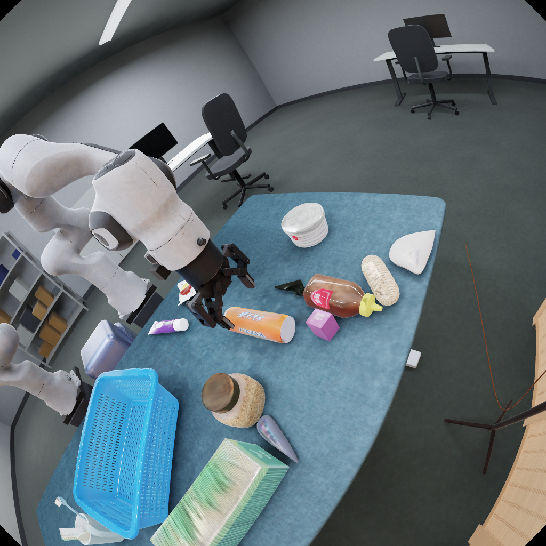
Give me the range from the camera to the surface at column 275, row 285.
59.1 centimetres.
Give me the range from the camera to the surface at column 421, row 267.
41.4 centimetres.
Give me the range from the camera to the orange soda can near column 249, row 318.
48.8 centimetres.
Give me the range from the camera to the reddish brown bottle near column 344, row 296.
42.3 centimetres.
Give me the range from the camera to the spice jar near column 248, row 389.
38.3 centimetres.
Give me the range from the camera to the blue basket near column 143, row 391.
49.7 centimetres.
Along the viewing direction, how far away is the surface at column 216, row 142?
199.3 centimetres.
From where the camera is, is the surface at column 107, row 350 the more distant one compared to the surface at column 263, row 359?
Yes.
